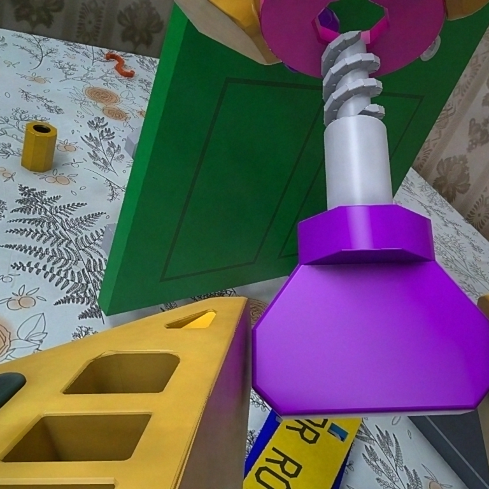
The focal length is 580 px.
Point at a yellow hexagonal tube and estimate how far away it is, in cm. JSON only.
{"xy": [46, 139], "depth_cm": 48.2}
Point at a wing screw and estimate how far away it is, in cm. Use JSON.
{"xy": [348, 313], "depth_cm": 8.2}
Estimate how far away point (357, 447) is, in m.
0.39
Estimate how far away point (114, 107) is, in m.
0.65
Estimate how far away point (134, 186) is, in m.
0.32
